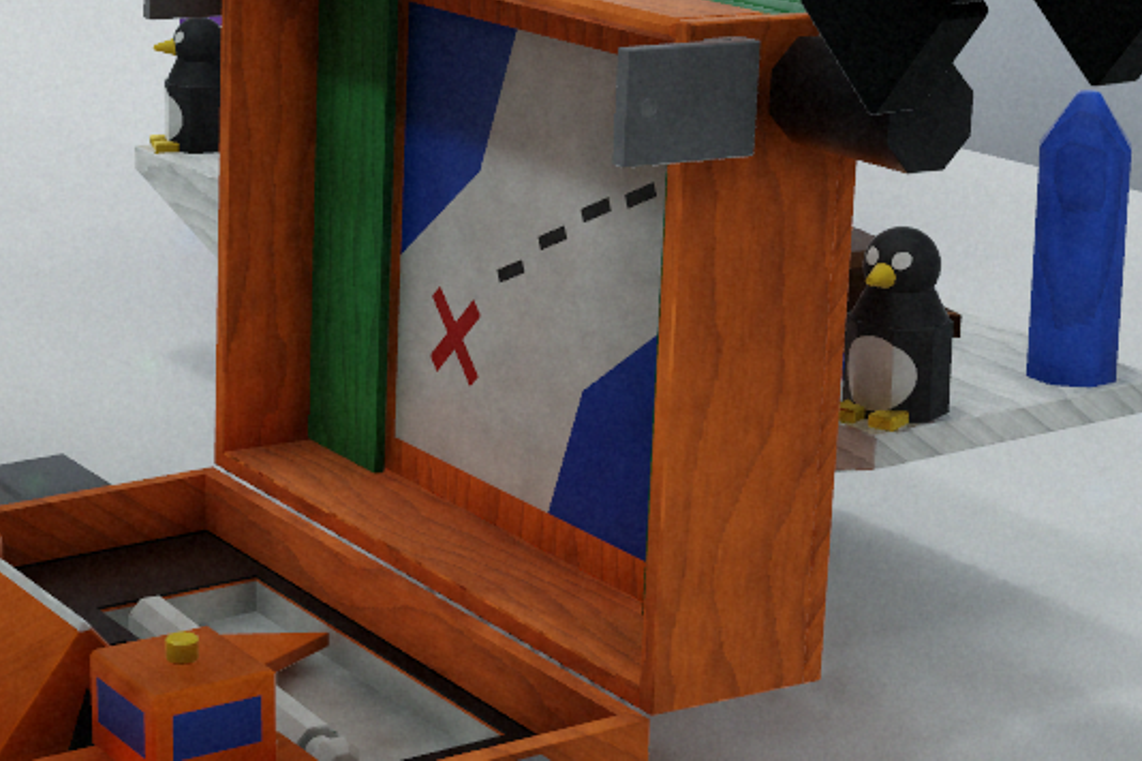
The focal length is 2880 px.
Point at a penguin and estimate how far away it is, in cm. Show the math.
Position in the image: (894, 394)
Edge pixels: (892, 431), (906, 226)
Apparent size = sqrt((906 - 892)**2 + (431 - 226)**2) = 205 px
Actual size ~ 2.9 cm
Depth = focal length * actual size / apparent size = 2880 * 2.9 / 205 = 40.7 cm
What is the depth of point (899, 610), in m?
0.455
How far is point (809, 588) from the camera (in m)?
0.371
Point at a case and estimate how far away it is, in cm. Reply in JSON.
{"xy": [796, 142], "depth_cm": 35.1}
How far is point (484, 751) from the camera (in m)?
0.353
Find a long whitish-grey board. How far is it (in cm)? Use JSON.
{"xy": [986, 390], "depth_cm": 42.3}
